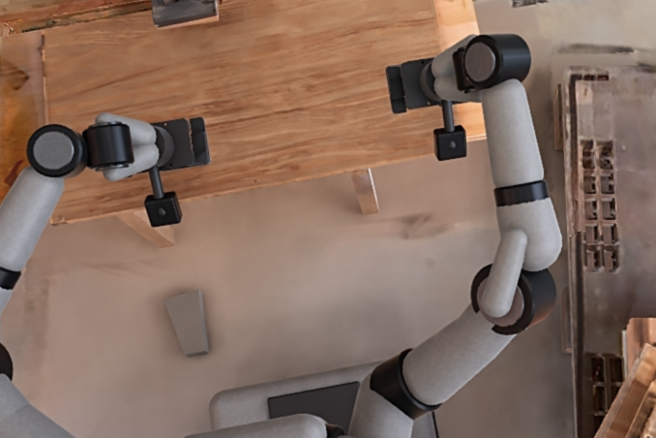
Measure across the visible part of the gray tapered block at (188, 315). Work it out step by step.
Real size ≈ 15.3 cm
Edges: (182, 294), (201, 355)
Size in pixels = sqrt((201 - 182)^2 + (355 - 294)^2) = 64 px
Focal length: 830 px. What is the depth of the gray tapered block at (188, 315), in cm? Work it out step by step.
Depth = focal length * real size / size in pixels = 830 * 15.3 / 64 = 198.4 cm
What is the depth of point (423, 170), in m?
2.099
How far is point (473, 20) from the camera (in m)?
1.320
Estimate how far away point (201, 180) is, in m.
1.256
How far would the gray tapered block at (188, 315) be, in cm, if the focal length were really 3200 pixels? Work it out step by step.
Depth = focal length * real size / size in pixels = 3200 * 15.3 / 64 = 765.0 cm
